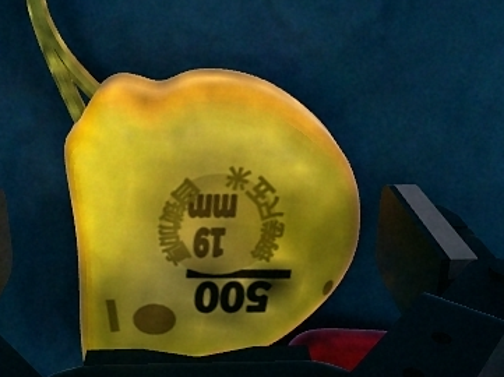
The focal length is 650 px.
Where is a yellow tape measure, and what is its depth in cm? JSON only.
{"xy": [191, 268], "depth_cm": 14.5}
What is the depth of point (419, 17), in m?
0.166
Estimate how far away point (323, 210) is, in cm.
14.3
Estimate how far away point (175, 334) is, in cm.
15.1
